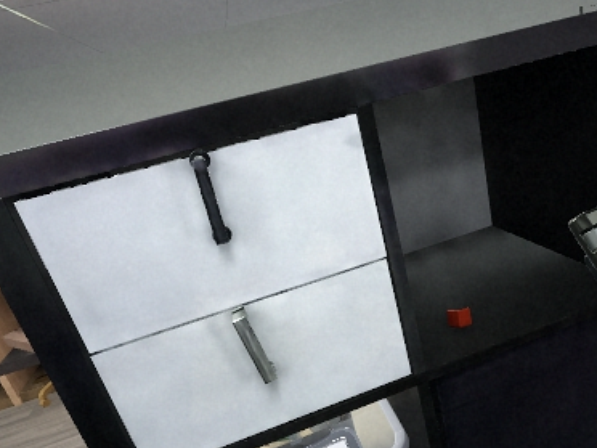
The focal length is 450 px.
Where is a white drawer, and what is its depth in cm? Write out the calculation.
Position in the image: (288, 338)
Edges: (119, 414), (399, 322)
Size in pixels = √((399 - 119)² + (414 - 322)²) = 295 px
Actual size ≈ 32.8 cm
Depth = focal length · actual size / size in pixels = 450 · 32.8 / 295 = 50.0 cm
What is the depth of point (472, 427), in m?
0.65
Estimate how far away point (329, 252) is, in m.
0.50
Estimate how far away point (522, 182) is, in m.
0.84
